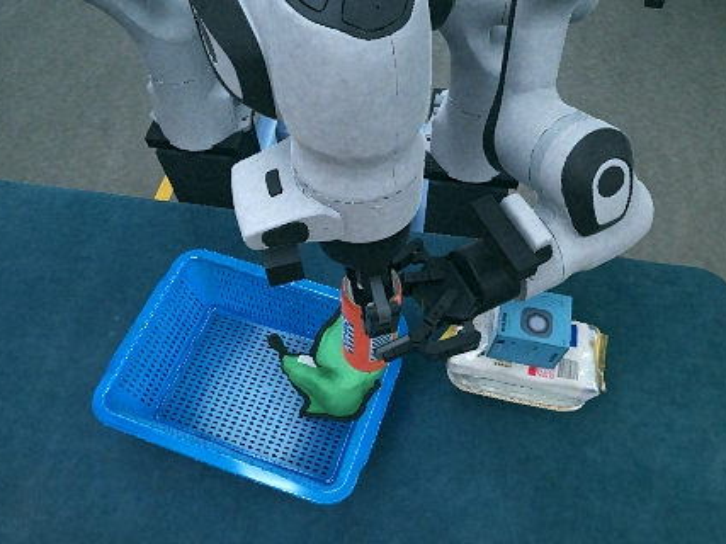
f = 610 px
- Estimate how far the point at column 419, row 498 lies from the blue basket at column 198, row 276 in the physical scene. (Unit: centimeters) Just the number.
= 44.3
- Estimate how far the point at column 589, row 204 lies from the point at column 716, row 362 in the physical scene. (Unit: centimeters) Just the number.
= 46.9
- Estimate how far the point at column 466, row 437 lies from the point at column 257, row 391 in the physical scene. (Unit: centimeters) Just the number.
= 30.5
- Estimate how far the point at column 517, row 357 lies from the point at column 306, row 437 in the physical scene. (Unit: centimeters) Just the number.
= 30.9
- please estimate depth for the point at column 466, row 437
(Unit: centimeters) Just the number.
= 84.8
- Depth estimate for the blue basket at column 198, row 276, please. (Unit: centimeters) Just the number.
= 90.7
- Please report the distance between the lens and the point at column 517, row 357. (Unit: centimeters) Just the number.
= 76.3
